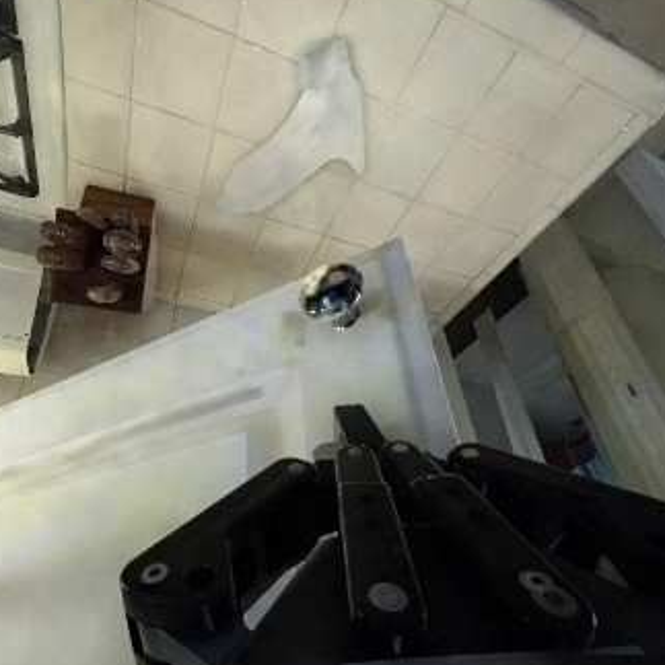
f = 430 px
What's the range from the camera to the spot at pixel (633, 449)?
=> 1439 mm
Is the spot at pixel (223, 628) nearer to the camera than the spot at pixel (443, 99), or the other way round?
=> the spot at pixel (223, 628)
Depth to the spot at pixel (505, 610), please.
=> 70 mm
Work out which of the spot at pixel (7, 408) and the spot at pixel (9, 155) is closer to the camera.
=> the spot at pixel (7, 408)
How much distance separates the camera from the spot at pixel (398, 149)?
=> 709 mm
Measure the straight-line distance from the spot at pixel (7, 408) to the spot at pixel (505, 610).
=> 366 mm
